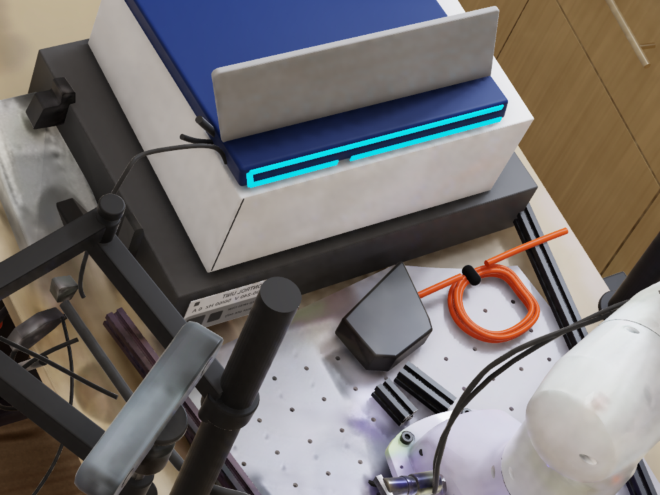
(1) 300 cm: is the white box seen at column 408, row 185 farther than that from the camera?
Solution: nope
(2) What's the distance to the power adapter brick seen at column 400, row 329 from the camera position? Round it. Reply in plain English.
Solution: About 207 cm.
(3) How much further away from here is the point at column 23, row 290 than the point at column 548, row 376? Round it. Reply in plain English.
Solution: 36 cm, approximately.
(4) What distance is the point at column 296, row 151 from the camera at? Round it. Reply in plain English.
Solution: Roughly 189 cm.
